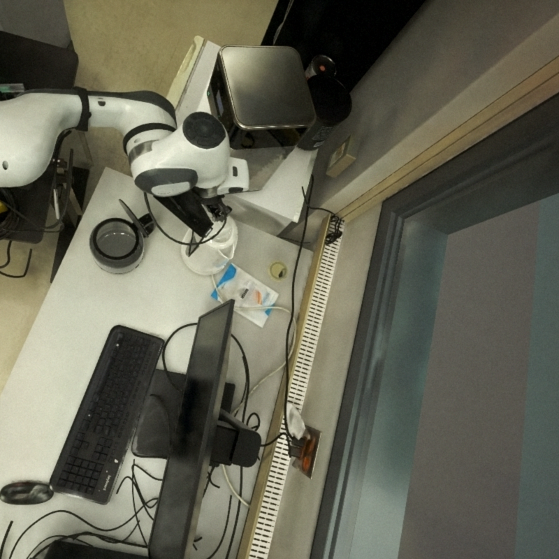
> the black keyboard @ (117, 411), width
(a) 16.3 centimeters
(b) 34.9 centimeters
(c) 7.6 centimeters
(d) 74.7 centimeters
a
> closest to cam between the black computer monitor @ (199, 446) and the black keyboard @ (117, 411)?
(a) the black computer monitor
(b) the black keyboard
a
